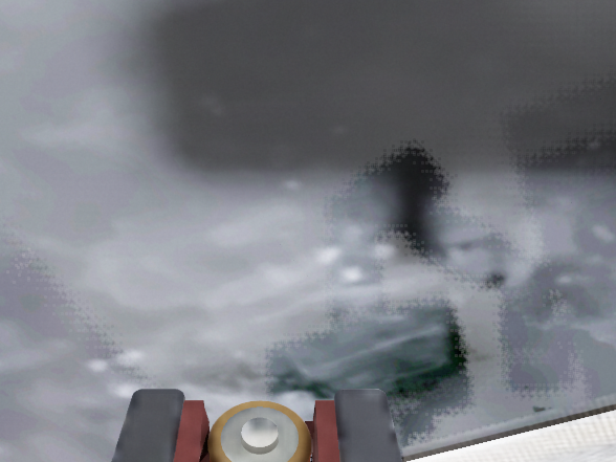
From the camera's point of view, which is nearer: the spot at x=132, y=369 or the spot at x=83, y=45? the spot at x=83, y=45
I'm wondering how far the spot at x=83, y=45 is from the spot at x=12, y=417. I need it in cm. 12.8 cm
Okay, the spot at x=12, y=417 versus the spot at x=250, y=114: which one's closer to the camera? the spot at x=250, y=114
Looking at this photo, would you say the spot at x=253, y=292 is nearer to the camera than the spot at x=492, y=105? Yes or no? no
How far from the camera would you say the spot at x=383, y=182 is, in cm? 18.2 cm
